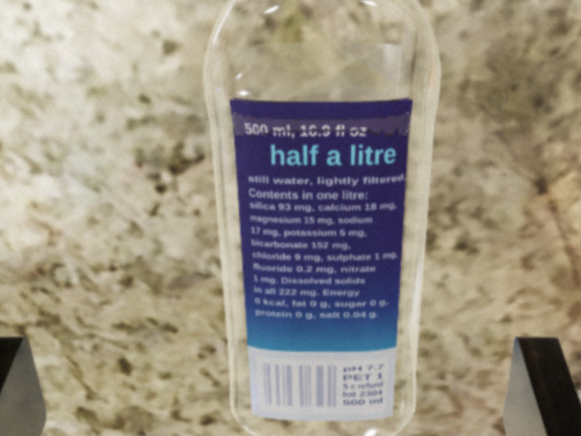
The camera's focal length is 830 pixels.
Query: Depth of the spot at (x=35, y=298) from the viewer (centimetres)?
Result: 31.2 cm
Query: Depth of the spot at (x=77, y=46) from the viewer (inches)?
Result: 10.2 in
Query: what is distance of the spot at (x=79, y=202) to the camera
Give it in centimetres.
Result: 28.9 cm
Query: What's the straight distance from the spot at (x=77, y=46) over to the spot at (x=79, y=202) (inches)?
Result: 2.2 in
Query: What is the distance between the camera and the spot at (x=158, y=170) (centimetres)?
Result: 28.1 cm
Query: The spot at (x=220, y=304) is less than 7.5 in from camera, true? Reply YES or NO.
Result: NO
